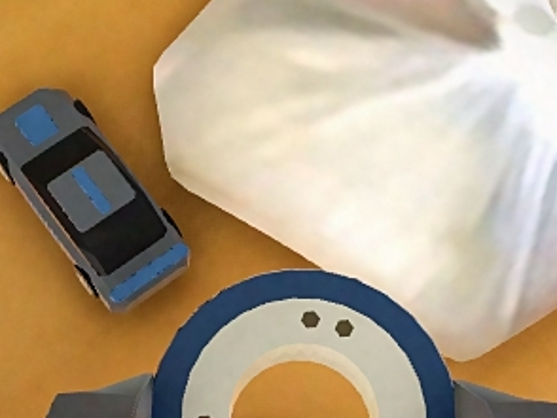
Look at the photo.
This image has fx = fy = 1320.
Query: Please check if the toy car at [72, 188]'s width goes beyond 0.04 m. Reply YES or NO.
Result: NO
